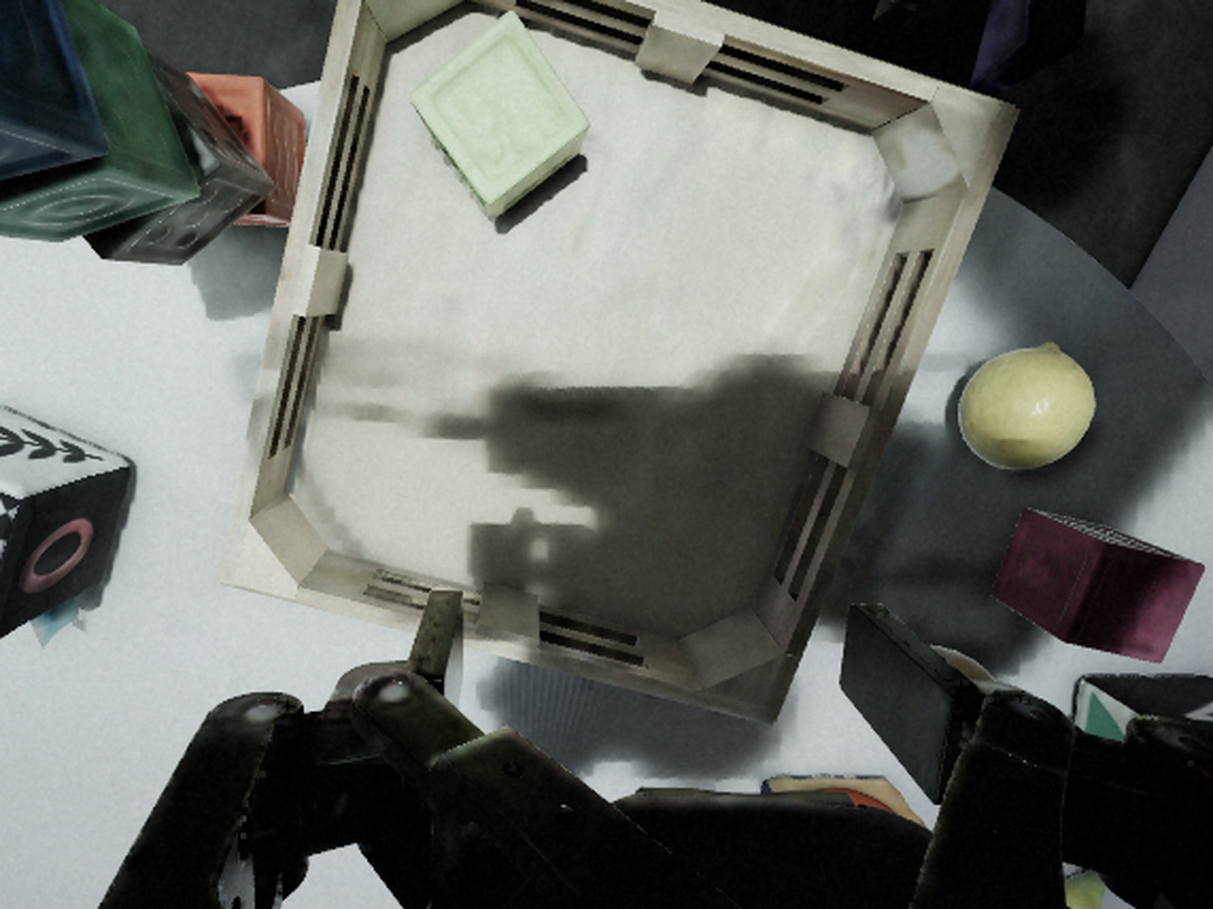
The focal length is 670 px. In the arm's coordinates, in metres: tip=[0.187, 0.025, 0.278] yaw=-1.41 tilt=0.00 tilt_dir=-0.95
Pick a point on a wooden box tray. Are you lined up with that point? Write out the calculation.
Wooden box tray: at (602, 449)
Spot straight below the gripper: (579, 441)
Offset right in the picture ≈ 0.013 m
Offset up in the picture ≈ -0.003 m
Picture right, in the arm's axes = (cos(yaw), sin(yaw)) = (cos(-1.41), sin(-1.41)) = (0.160, -0.987)
Picture up, in the arm's axes = (-sin(yaw), cos(yaw)) = (0.987, 0.160)
Move = offset right · picture right + offset up · picture up = 0.013 · (0.160, -0.987) + (-0.003) · (0.987, 0.160) = (-0.001, -0.013) m
Target = tip + move = (0.187, 0.025) + (-0.001, -0.013) = (0.186, 0.012) m
Length of the move = √((-0.001)² + (-0.013)²) = 0.013 m
Lined up (within 0.02 m)? 0.013 < 0.02, so yes
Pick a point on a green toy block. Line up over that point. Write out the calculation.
Green toy block: at (489, 126)
Spot straight below the gripper: (579, 441)
Offset right in the picture ≈ -0.046 m
Offset up in the picture ≈ 0.140 m
Picture right, in the arm's axes = (cos(yaw), sin(yaw)) = (cos(-1.41), sin(-1.41)) = (0.160, -0.987)
Picture up, in the arm's axes = (-sin(yaw), cos(yaw)) = (0.987, 0.160)
Move = offset right · picture right + offset up · picture up = -0.046 · (0.160, -0.987) + 0.140 · (0.987, 0.160) = (0.131, 0.068) m
Target = tip + move = (0.187, 0.025) + (0.131, 0.068) = (0.318, 0.093) m
Length of the move = √(0.131² + 0.068²) = 0.148 m
Lined up to begin with (within 0.02 m)? 0.148 ≥ 0.02, so no
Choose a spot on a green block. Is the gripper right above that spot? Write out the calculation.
Green block: at (115, 190)
Spot straight below the gripper: (579, 441)
Offset right in the picture ≈ -0.149 m
Offset up in the picture ≈ 0.100 m
Picture right, in the arm's axes = (cos(yaw), sin(yaw)) = (cos(-1.41), sin(-1.41)) = (0.160, -0.987)
Picture up, in the arm's axes = (-sin(yaw), cos(yaw)) = (0.987, 0.160)
Move = offset right · picture right + offset up · picture up = -0.149 · (0.160, -0.987) + 0.100 · (0.987, 0.160) = (0.075, 0.163) m
Target = tip + move = (0.187, 0.025) + (0.075, 0.163) = (0.262, 0.188) m
Length of the move = √(0.075² + 0.163²) = 0.179 m
Lined up (within 0.02 m)? 0.179 ≥ 0.02, so no
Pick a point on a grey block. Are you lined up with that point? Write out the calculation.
Grey block: at (226, 173)
Spot straight below the gripper: (579, 441)
Offset right in the picture ≈ -0.134 m
Offset up in the picture ≈ 0.112 m
Picture right, in the arm's axes = (cos(yaw), sin(yaw)) = (cos(-1.41), sin(-1.41)) = (0.160, -0.987)
Picture up, in the arm's axes = (-sin(yaw), cos(yaw)) = (0.987, 0.160)
Move = offset right · picture right + offset up · picture up = -0.134 · (0.160, -0.987) + 0.112 · (0.987, 0.160) = (0.089, 0.150) m
Target = tip + move = (0.187, 0.025) + (0.089, 0.150) = (0.276, 0.175) m
Length of the move = √(0.089² + 0.150²) = 0.174 m
Lined up (within 0.02 m)? 0.174 ≥ 0.02, so no
